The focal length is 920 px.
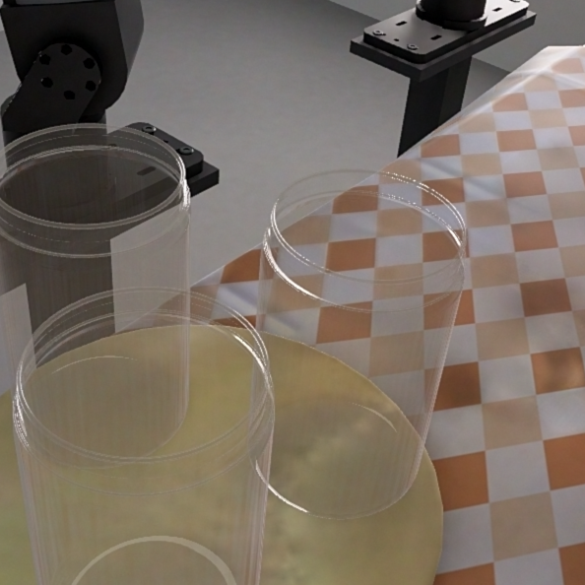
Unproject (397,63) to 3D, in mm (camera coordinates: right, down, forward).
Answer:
(94, -205, 816)

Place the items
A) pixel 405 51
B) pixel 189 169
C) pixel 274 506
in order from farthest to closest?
pixel 405 51
pixel 189 169
pixel 274 506

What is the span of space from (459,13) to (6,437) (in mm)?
604

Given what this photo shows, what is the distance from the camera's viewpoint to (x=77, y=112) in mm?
516

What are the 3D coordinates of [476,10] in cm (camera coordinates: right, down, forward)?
(17.2, -26.4, 84.9)

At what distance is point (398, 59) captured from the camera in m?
0.815

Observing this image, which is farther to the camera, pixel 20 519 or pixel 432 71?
pixel 432 71

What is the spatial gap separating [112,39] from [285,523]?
0.272 meters

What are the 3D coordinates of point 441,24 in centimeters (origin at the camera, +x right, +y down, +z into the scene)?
(14.1, -25.3, 85.5)

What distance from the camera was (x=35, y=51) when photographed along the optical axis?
0.501m

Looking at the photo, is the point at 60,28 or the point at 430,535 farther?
the point at 60,28

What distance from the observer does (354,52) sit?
844 mm

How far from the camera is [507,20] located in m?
0.898

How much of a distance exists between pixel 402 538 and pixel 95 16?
308mm

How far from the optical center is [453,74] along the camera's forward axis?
89.4 cm

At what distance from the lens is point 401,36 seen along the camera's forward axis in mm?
830

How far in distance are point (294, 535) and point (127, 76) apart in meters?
0.268

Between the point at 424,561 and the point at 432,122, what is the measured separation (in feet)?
2.012

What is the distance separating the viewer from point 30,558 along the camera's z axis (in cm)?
37.7

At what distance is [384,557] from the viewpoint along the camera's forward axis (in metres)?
0.389

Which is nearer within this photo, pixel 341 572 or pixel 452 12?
pixel 341 572

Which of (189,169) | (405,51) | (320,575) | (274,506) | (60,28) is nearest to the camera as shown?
(320,575)

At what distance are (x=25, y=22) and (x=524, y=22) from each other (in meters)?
0.586
